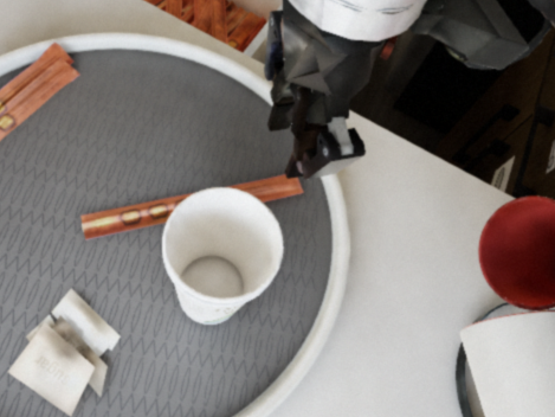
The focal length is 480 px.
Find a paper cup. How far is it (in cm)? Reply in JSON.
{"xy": [231, 249], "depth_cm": 43.0}
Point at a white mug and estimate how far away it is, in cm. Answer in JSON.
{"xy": [536, 247], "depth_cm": 44.0}
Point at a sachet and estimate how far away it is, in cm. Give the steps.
Location: (57, 359)
Endpoints: (26, 347), (83, 390)
Apparent span = √((83 - 26)² + (390 - 347)²) = 71 px
Actual span ≈ 6.1 cm
Distance = focal length · actual span / apparent span = 480 · 6.1 / 71 = 41.2 cm
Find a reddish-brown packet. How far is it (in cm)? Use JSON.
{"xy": [107, 223], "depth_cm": 45.4}
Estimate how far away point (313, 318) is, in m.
0.454
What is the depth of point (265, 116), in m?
0.549
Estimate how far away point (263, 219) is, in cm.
36.6
